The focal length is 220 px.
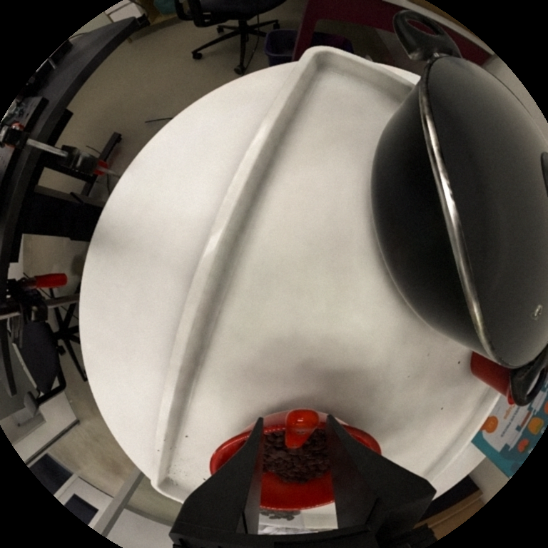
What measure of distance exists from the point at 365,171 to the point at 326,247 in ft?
0.276

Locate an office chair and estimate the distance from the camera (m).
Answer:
(242, 31), 0.700 m

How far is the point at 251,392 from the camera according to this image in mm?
187

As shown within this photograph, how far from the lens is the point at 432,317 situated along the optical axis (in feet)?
0.389

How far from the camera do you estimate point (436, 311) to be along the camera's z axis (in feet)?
0.352

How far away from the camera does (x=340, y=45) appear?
0.555 m

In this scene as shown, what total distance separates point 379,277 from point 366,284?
1.4cm

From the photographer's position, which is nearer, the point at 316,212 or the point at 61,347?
the point at 316,212

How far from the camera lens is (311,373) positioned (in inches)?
7.27

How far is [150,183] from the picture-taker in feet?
0.599

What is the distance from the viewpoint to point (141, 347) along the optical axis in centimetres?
19.3

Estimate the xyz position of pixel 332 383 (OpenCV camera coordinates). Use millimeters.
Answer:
(57, 106, 185)

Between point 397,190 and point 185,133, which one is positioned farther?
point 185,133

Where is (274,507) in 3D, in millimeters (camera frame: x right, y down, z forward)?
(0, 263, 140)

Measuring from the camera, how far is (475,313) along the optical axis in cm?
6.8

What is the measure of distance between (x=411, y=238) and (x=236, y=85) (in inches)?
9.25

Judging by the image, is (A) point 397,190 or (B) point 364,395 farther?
(B) point 364,395

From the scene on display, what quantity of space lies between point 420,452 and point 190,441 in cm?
32.8
